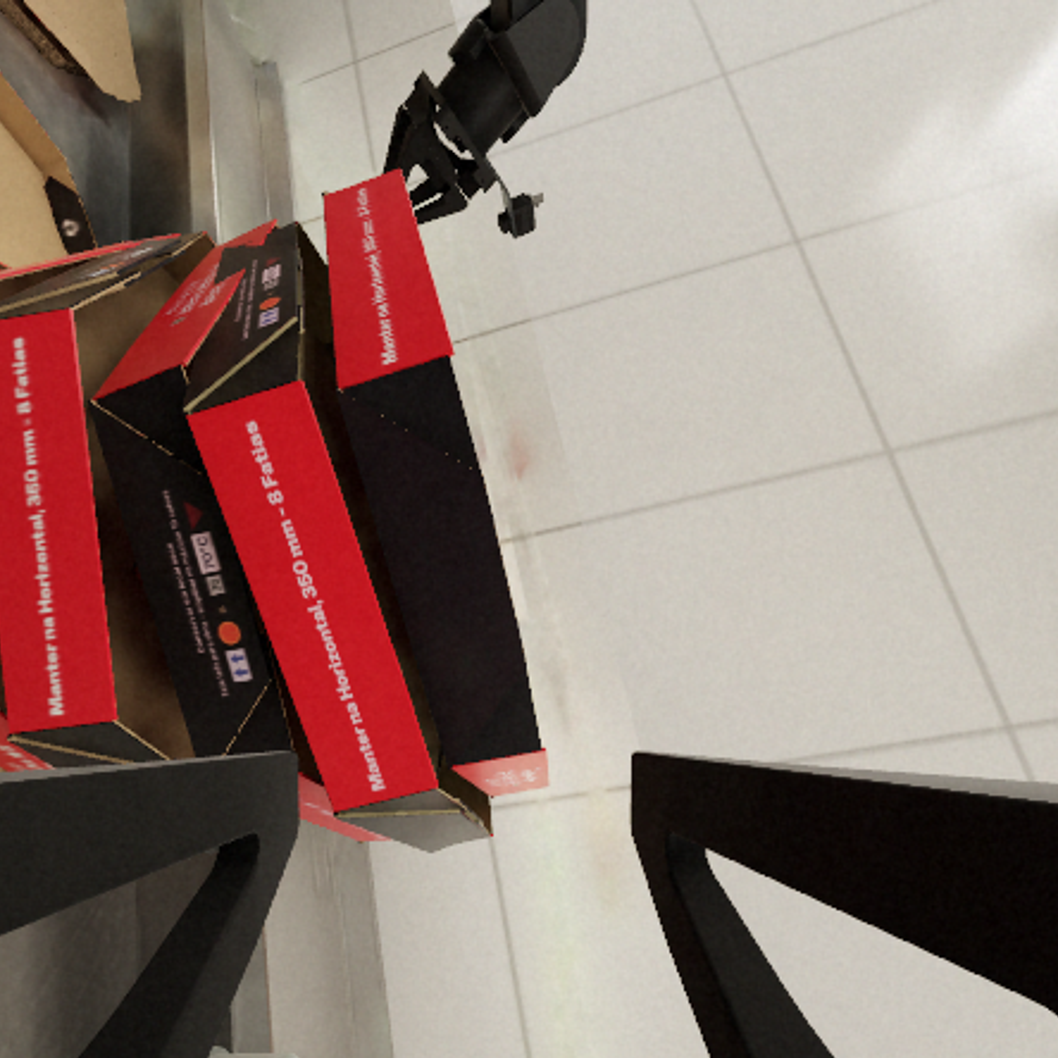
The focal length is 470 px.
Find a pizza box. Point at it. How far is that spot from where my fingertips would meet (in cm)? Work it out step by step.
Where the fingertips would meet: at (464, 793), depth ≈ 8.0 cm
Pizza box: at (401, 303), depth ≈ 16.6 cm
Ahead = object depth - fingertip depth = 16.6 - 8.0 = 8.6 cm
Right of the fingertips ≈ -2.5 cm
Down from the fingertips ≈ -13.2 cm
Distance = √(ahead² + right² + down²) = √(8.6² + (-2.5)² + (-13.2)²) = 16.0 cm
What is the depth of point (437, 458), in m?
0.15
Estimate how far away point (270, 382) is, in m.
0.15
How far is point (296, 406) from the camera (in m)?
0.15
